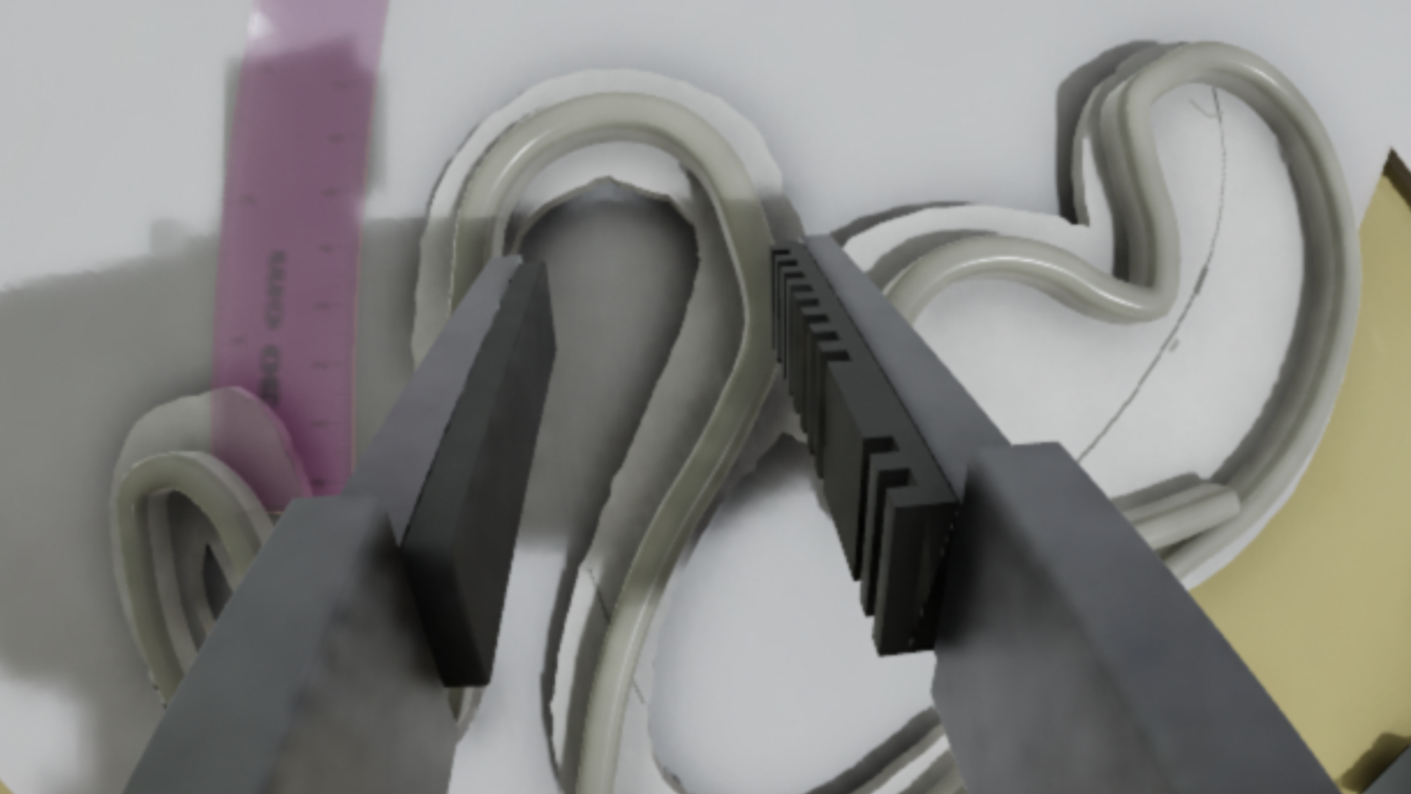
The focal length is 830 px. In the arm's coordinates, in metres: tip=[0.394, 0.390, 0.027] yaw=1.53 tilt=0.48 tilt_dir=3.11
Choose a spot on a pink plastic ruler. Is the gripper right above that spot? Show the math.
Pink plastic ruler: pixel (262, 440)
Going straight down, the gripper lands at: (666, 329)
Gap right in the picture ≈ -0.071 m
Gap up in the picture ≈ -0.014 m
Picture right, in the arm's axes = (cos(yaw), sin(yaw)) = (cos(1.53), sin(1.53)) = (0.041, 0.999)
Picture up, in the arm's axes = (-sin(yaw), cos(yaw)) = (-0.999, 0.041)
Move = gap right × picture right + gap up × picture up = -0.071 × (0.041, 0.999) + (-0.014) × (-0.999, 0.041) = (0.011, -0.072) m
Target = tip + move = (0.394, 0.390) + (0.011, -0.072) = (0.405, 0.318) m
Length of the move = √(0.011² + (-0.072)²) = 0.073 m
Lined up (within 0.02 m)? 0.073 ≥ 0.02, so no
